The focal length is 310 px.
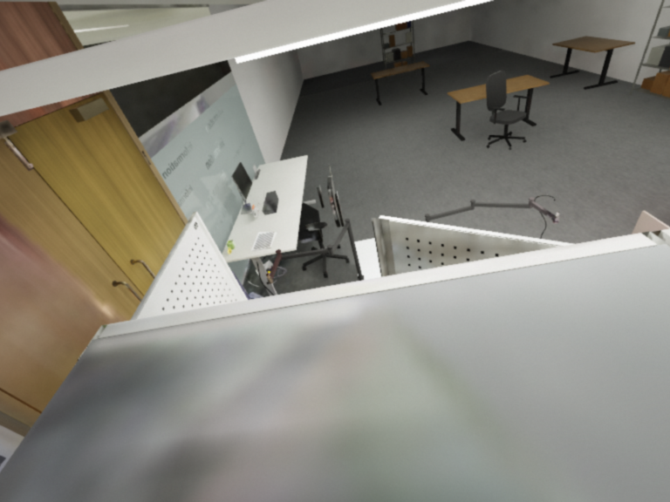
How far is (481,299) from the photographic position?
0.620 metres

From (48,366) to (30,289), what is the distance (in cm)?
36.8

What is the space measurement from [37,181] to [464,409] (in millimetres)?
2111

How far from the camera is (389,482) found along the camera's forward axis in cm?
42.3

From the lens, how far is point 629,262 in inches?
24.00

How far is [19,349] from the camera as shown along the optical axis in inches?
54.91

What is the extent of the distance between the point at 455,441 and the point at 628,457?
206 millimetres

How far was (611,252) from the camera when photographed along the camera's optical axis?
63.7 cm

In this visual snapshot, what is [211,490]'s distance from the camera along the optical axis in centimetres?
46.4

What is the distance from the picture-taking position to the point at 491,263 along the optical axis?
26.93 inches

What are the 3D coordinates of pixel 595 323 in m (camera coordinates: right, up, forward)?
(0.450, -0.126, 0.529)

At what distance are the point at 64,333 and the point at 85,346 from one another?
5.26 inches

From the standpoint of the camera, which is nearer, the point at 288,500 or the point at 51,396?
the point at 288,500

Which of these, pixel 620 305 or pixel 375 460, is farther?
pixel 620 305

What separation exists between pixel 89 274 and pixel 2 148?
2.287 feet

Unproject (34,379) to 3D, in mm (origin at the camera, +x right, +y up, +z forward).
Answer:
(-1336, -577, 1429)

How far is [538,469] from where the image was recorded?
398 millimetres

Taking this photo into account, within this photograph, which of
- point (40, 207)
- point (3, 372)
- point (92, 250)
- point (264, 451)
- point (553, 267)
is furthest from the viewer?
point (92, 250)

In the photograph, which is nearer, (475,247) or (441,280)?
(441,280)

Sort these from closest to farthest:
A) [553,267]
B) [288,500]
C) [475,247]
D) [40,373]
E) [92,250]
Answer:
[288,500], [553,267], [475,247], [40,373], [92,250]

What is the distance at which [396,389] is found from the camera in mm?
518

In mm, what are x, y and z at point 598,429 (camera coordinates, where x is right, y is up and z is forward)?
(359, -242, 416)

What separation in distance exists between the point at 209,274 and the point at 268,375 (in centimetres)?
84.9
